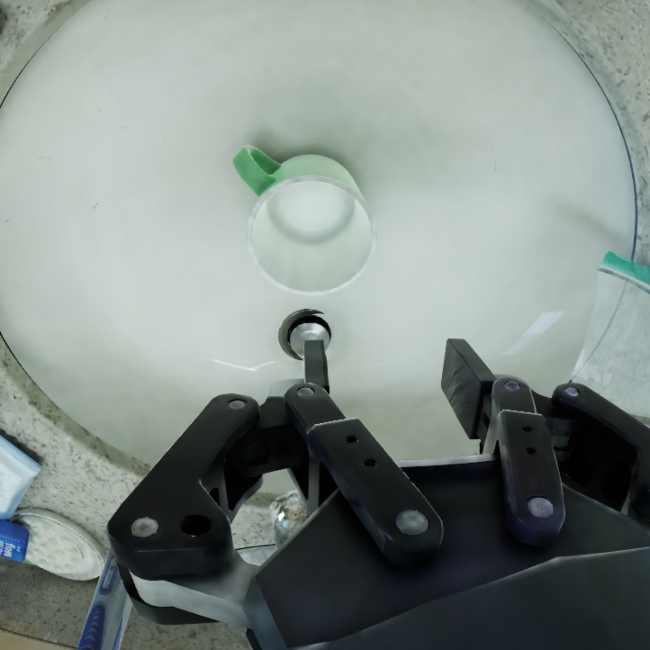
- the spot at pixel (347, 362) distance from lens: 16.3 inches
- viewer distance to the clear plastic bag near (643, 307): 9.5 inches
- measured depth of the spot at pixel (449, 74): 10.9 inches
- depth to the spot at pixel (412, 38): 10.3 inches
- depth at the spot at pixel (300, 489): 4.7 inches
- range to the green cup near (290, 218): 13.4 inches
